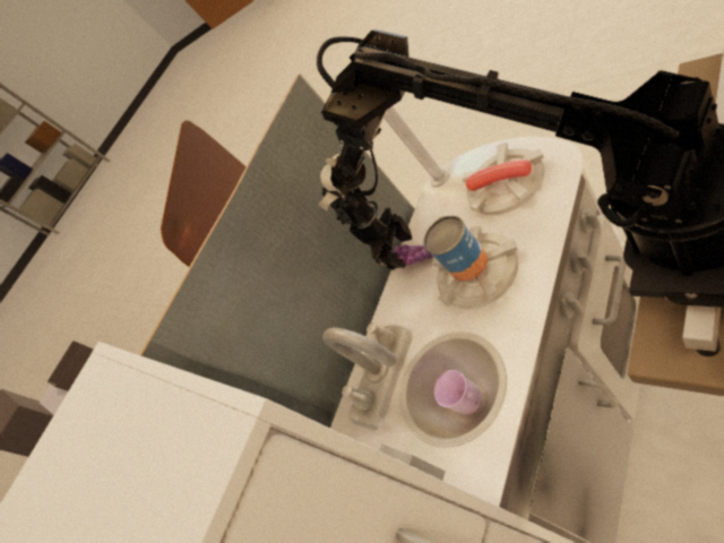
Query: how far away is the purple cup at (447,388) from the camera in this shot
a: 0.685 m
b: 0.406 m
Result: a
Query: Find the distance between the cupboard door at (591,454) and the can at (462,246).
a: 0.554 m
b: 0.381 m
Result: b
Query: what is distance of the spot at pixel (570,488) to the camera
a: 0.320 m
b: 1.358 m
c: 0.660 m
Result: c
Query: Find the distance between the red sausage at (491,173) and the camera.
a: 0.754 m
b: 3.378 m
c: 2.049 m
d: 1.243 m
Result: a
Query: Estimate how far from the lens the can at (462,246) is.
a: 0.647 m
b: 0.301 m
Result: a
Query: What's the camera depth reading for the cupboard door at (591,454)?
a: 1.147 m
b: 0.717 m
c: 0.448 m
Result: b
Query: How far back from the lens is the tap handle at (351,393)?
a: 0.671 m
b: 0.315 m
Result: a
Query: what depth is the spout at (333,338) at
a: 0.283 m
b: 1.288 m
c: 0.604 m
d: 2.745 m
Result: c
